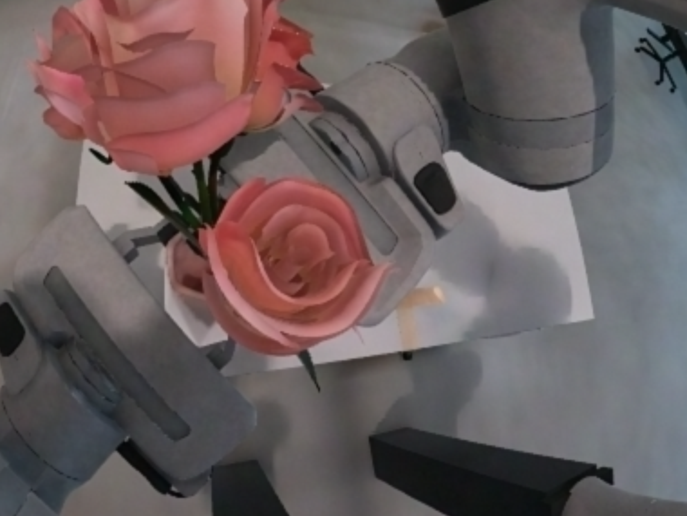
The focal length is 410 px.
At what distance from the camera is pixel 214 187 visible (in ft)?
0.584

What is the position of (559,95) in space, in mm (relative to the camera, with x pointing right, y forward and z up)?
(106, 179, 88)

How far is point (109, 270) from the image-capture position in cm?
23.9

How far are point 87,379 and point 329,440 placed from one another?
1074 millimetres

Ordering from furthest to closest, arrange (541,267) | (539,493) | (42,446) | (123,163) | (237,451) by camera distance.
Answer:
(237,451) → (541,267) → (539,493) → (42,446) → (123,163)

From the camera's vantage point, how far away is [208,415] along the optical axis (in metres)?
0.236

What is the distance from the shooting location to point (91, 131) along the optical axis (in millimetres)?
109

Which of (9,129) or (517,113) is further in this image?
(9,129)

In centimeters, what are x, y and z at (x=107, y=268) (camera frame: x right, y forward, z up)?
(-15.5, 23.9, -0.2)

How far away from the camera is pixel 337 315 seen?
122 millimetres

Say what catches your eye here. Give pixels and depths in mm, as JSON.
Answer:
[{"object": "rose", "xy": [174, 49], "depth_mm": 94}]

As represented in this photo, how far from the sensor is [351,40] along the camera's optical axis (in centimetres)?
160.4

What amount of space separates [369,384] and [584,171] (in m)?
1.136

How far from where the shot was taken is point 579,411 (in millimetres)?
1506

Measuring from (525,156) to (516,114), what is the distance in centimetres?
2.8

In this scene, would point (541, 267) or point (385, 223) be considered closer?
point (385, 223)

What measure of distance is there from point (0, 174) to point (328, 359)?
133.9 centimetres

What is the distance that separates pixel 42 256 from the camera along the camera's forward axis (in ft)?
0.737
